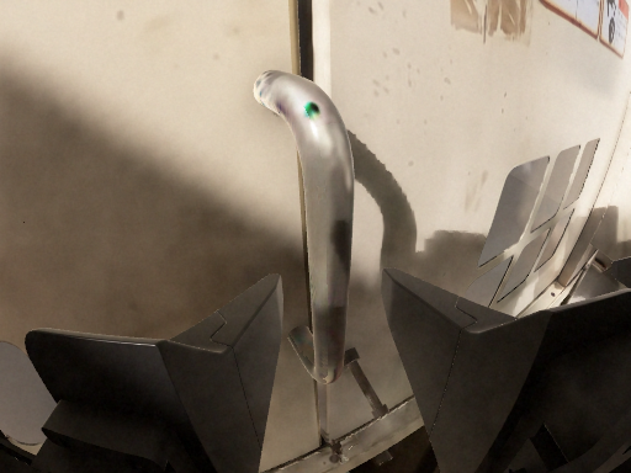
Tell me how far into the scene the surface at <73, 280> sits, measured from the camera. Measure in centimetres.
Depth: 8.5 cm.
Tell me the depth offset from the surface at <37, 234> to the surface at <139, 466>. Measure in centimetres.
Just about -3.9 cm.
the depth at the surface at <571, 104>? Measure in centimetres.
Close to 18.2 cm.
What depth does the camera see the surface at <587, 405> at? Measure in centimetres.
About 2.6 cm from the camera.
